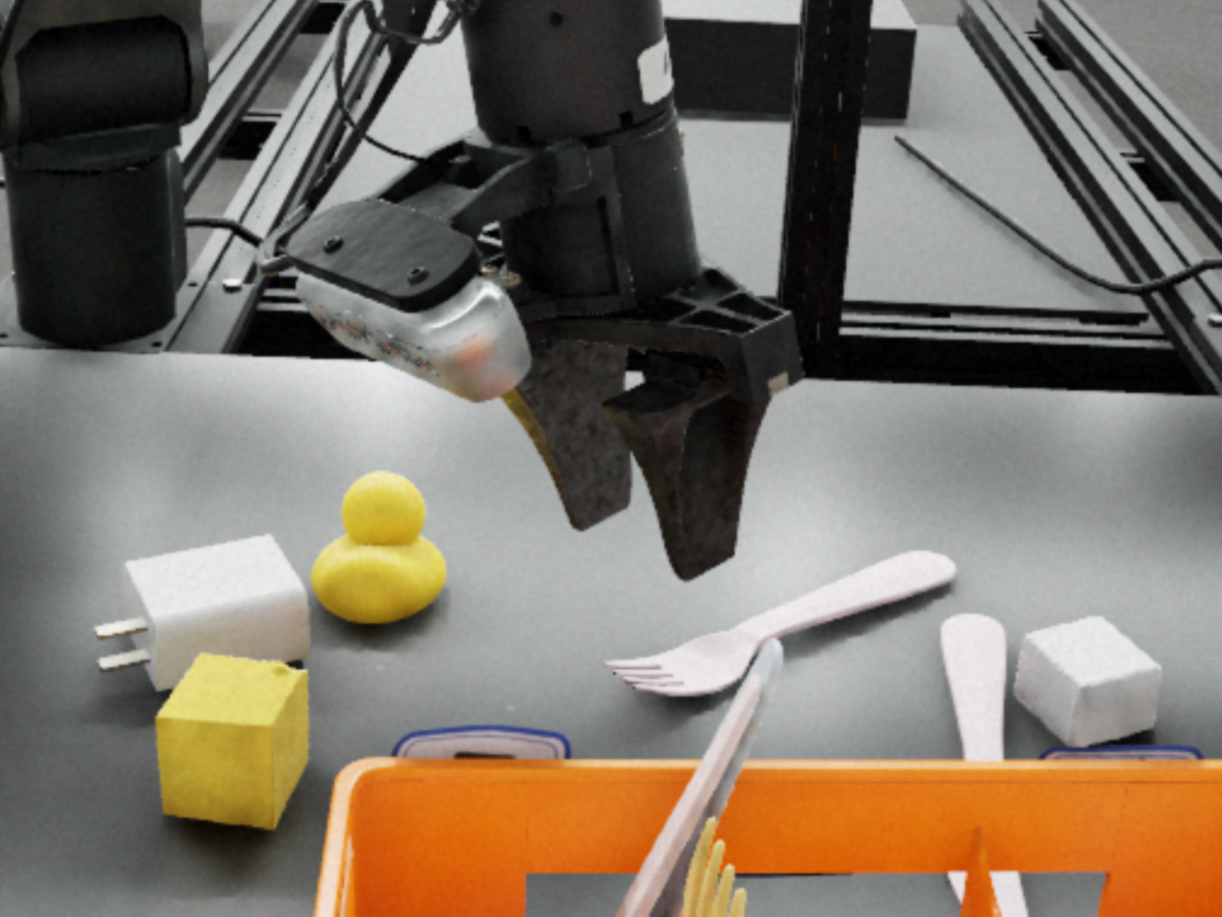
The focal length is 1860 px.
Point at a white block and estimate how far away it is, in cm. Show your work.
Position in the image: (1094, 665)
Edges: (1018, 700), (1156, 663)
Apparent size = sqrt((1156 - 1018)^2 + (700 - 663)^2) = 143 px
True size ≈ 4.7 cm
Depth = focal length * true size / apparent size = 1860 * 4.7 / 143 = 61.1 cm
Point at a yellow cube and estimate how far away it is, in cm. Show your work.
Position in the image: (263, 716)
Edges: (220, 821), (242, 657)
Apparent size = sqrt((242 - 220)^2 + (821 - 657)^2) = 165 px
True size ≈ 4.8 cm
Depth = focal length * true size / apparent size = 1860 * 4.8 / 165 = 54.1 cm
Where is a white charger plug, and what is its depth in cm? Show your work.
Position in the image: (229, 605)
Edges: (97, 635), (305, 595)
Apparent size = sqrt((305 - 97)^2 + (635 - 595)^2) = 212 px
True size ≈ 6.6 cm
Depth = focal length * true size / apparent size = 1860 * 6.6 / 212 = 57.9 cm
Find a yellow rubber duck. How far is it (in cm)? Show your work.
Position in the image: (377, 573)
Edges: (357, 623), (416, 489)
Apparent size = sqrt((416 - 357)^2 + (623 - 489)^2) = 146 px
True size ≈ 5.1 cm
Depth = focal length * true size / apparent size = 1860 * 5.1 / 146 = 65.0 cm
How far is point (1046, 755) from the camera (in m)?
0.38
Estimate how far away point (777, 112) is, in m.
1.38
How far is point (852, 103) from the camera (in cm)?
87.4
